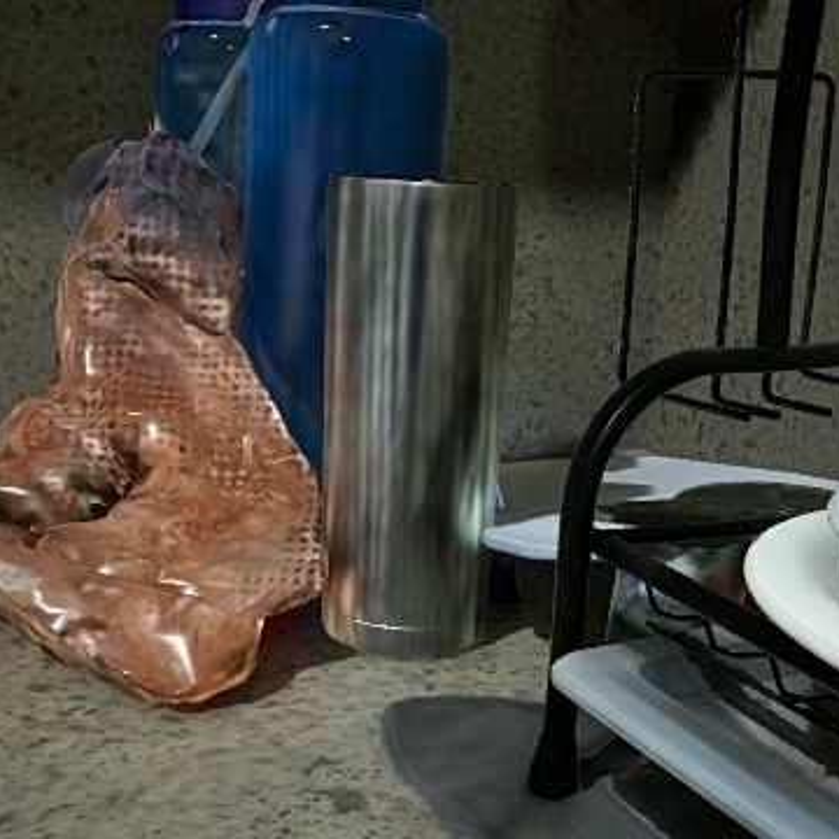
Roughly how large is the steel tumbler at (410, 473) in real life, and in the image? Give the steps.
Actual size: about 18.6 cm
Endpoints: (402, 657), (423, 177)
Size in the image = sqrt((423 - 402)^2 + (657 - 177)^2) = 480 px
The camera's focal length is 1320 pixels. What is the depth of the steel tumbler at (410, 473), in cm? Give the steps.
Depth = focal length * actual size / size in the image = 1320 * 18.6 / 480 = 51.2 cm
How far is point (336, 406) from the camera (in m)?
0.52
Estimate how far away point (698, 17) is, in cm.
85.2
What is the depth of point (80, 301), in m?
0.58
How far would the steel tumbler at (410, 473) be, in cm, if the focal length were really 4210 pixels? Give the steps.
Depth = focal length * actual size / size in the image = 4210 * 18.6 / 480 = 163.1 cm
